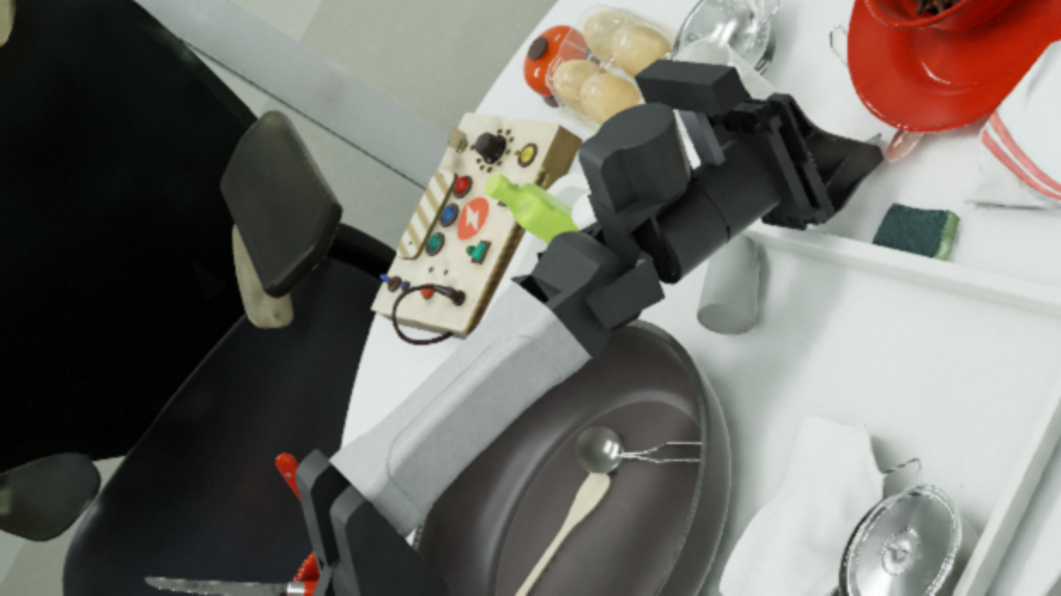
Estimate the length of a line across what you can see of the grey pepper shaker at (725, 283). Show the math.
Real span ~ 3.9 cm
Edges: (704, 282), (756, 286)
Apparent span = sqrt((756 - 704)**2 + (286 - 282)**2) = 52 px
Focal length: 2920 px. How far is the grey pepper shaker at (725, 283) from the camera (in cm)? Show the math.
Depth = focal length * real span / apparent span = 2920 * 3.9 / 52 = 219.0 cm
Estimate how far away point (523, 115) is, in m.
2.558
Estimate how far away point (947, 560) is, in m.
1.862
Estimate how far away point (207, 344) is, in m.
3.255
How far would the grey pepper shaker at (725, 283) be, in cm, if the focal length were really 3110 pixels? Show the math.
Depth = focal length * real span / apparent span = 3110 * 3.9 / 52 = 233.2 cm
